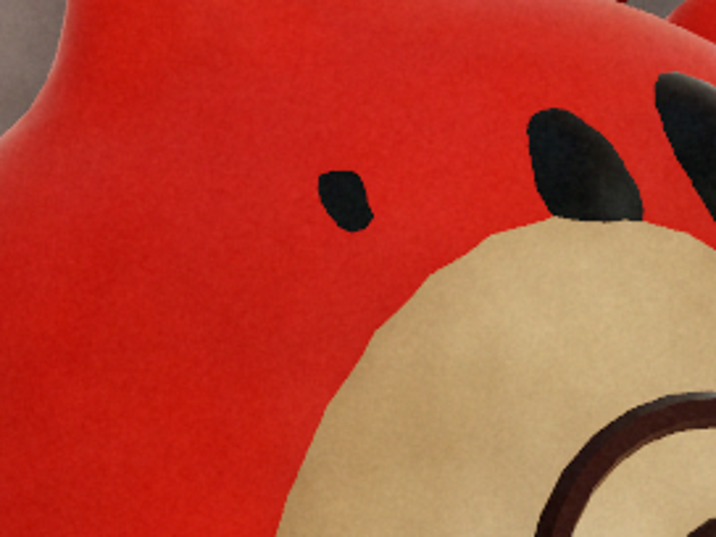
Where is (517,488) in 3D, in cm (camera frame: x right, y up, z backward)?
(0.4, -0.6, -4.9)

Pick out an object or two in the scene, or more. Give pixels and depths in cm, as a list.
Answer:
- red figure keychain [477,330]: 5.1 cm

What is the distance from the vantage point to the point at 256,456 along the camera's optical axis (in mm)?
51

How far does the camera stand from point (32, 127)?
2.47 inches

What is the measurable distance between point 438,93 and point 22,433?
16mm

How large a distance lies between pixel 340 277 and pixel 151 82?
0.01 m

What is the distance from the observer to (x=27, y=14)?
105 millimetres

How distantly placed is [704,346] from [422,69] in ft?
0.04

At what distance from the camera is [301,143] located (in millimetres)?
57

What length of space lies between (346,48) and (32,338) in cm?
1.4

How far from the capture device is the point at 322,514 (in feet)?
0.16

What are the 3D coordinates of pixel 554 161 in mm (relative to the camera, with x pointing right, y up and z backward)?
(6, 3, -56)

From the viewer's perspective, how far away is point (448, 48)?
0.197ft

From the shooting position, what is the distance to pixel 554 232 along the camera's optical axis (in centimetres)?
5.4

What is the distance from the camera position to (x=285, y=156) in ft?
0.18
